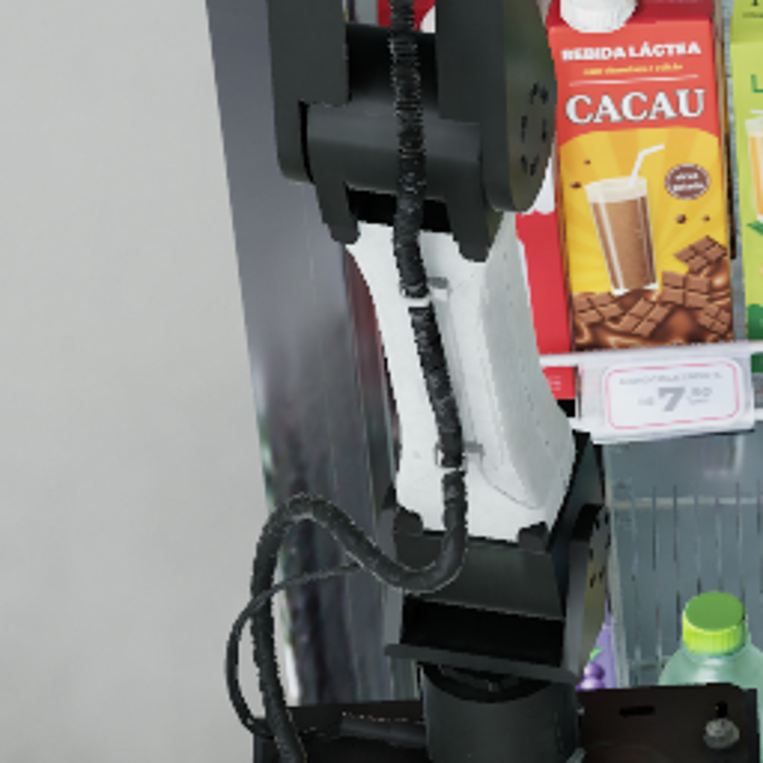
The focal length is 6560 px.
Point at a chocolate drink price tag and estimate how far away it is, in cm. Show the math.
Position in the image: (621, 409)
Endpoints: (581, 400), (751, 389)
Span in the image = √((751 − 581)² + (400 − 389)²) = 170 px
Physical span ≈ 7.6 cm
Distance from the camera = focal length × physical span / span in the image = 6560 × 7.6 / 170 = 293.3 cm
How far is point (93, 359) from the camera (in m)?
3.691
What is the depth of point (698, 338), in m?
2.944
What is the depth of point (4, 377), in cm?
369.5
